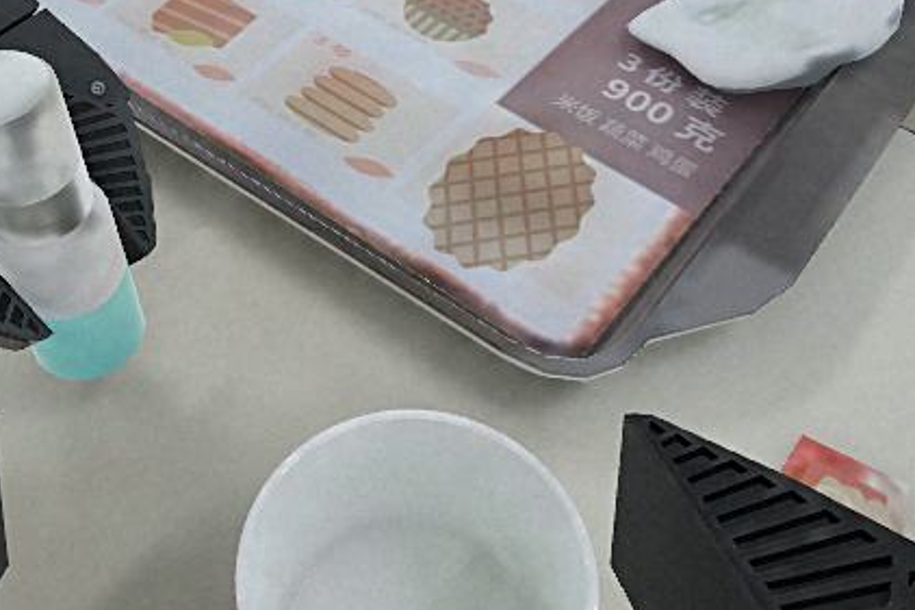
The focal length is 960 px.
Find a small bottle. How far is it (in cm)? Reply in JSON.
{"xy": [89, 341], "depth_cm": 28.3}
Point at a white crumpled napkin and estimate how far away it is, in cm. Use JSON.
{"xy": [842, 9], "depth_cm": 37.0}
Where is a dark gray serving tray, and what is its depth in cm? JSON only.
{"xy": [831, 146], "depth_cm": 34.7}
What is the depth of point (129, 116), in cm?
28.6
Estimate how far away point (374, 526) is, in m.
0.273
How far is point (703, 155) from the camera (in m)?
0.368
